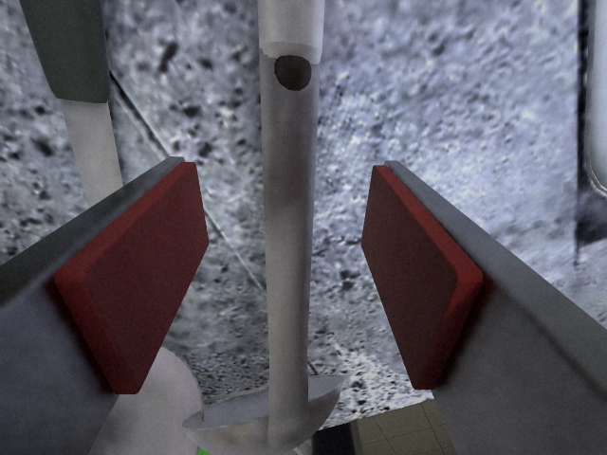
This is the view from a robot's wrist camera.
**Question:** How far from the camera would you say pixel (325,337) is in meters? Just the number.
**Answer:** 0.19

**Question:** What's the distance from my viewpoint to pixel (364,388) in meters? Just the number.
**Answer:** 0.22

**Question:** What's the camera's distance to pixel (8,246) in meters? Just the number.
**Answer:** 0.15

